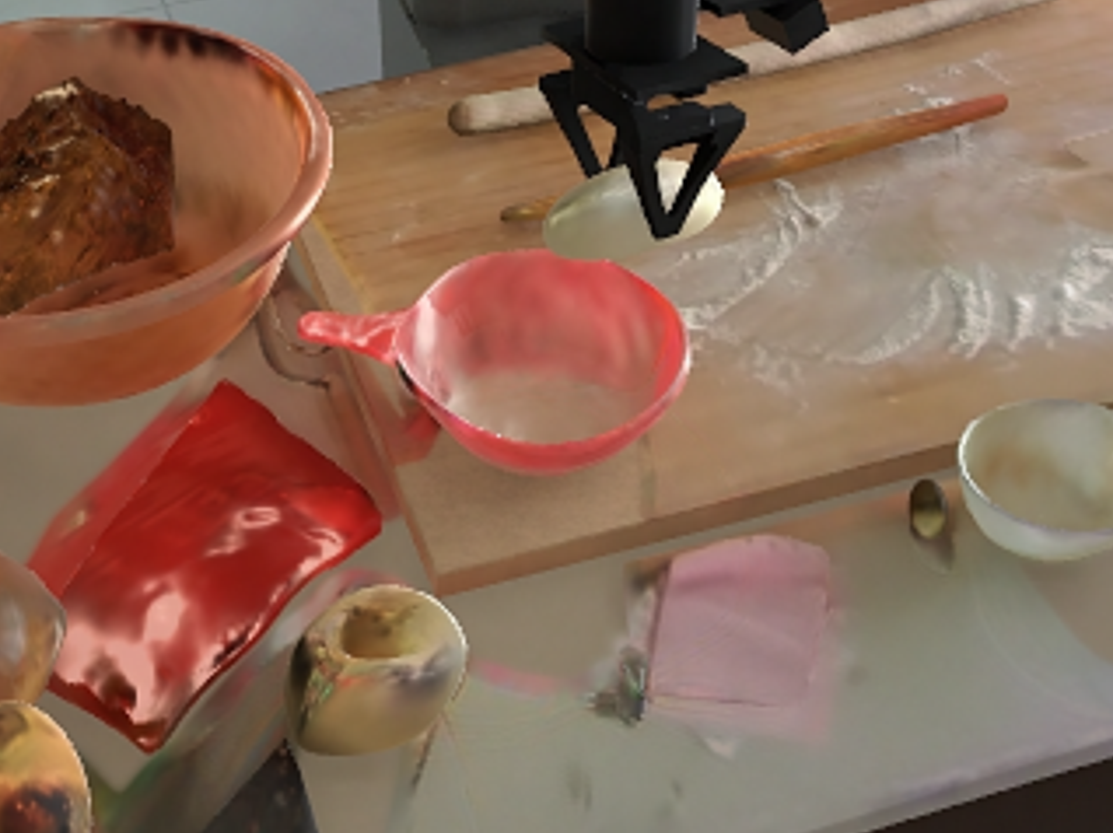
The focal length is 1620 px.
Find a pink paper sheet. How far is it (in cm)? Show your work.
Pixel: (698, 645)
Opposite edges: (626, 619), (821, 619)
Size in pixels = 821 - 626 = 195 px
True size: about 10.3 cm
Depth = focal length * true size / size in pixels = 1620 * 10.3 / 195 = 85.6 cm
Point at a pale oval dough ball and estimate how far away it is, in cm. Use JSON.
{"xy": [596, 218], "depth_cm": 87.4}
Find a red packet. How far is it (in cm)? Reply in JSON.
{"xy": [215, 491], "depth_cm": 93.1}
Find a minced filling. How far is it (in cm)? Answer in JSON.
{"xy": [47, 176], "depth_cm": 108.0}
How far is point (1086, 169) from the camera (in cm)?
110.8
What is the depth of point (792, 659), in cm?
84.4
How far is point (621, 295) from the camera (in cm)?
97.8
